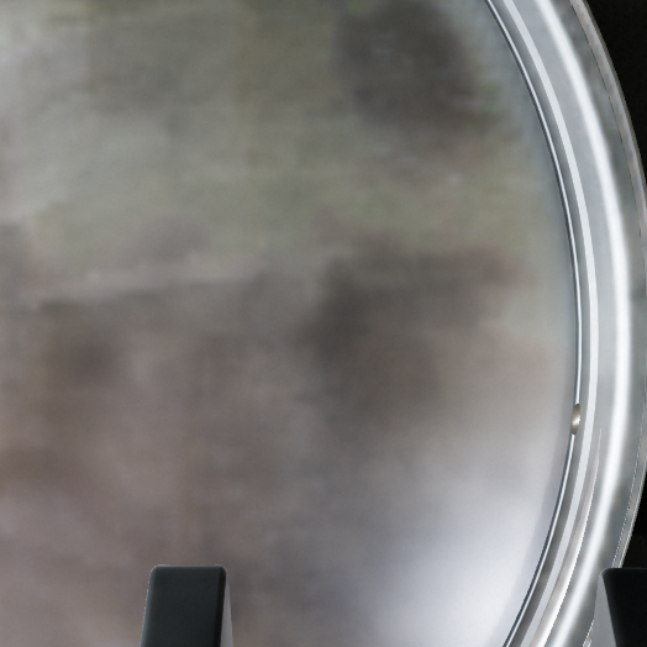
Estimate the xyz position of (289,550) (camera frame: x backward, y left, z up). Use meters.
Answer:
(-0.302, 0.007, -0.047)

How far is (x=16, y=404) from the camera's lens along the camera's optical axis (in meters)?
0.301

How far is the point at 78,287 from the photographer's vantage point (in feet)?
0.990

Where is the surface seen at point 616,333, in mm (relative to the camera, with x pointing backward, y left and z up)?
(-296, -59, -2)

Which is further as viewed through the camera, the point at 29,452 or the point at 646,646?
the point at 29,452

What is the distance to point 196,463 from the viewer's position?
0.988 feet

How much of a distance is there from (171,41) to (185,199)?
0.033 m

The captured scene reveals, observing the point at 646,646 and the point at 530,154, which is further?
the point at 530,154

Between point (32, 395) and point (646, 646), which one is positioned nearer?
point (646, 646)

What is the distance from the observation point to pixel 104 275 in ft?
0.991

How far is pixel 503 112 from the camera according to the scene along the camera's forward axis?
310 millimetres

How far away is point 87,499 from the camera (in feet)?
0.989

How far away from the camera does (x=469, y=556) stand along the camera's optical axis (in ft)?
1.001

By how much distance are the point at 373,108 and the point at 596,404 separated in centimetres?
7.7

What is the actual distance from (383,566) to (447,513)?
0.057 ft

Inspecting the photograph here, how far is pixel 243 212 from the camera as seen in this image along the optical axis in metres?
0.303

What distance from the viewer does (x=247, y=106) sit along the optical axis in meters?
0.306

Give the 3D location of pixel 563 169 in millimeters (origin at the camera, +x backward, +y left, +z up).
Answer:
(-308, -50, 32)

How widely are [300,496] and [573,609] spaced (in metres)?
0.060

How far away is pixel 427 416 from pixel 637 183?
0.209 ft

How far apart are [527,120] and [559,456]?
71mm
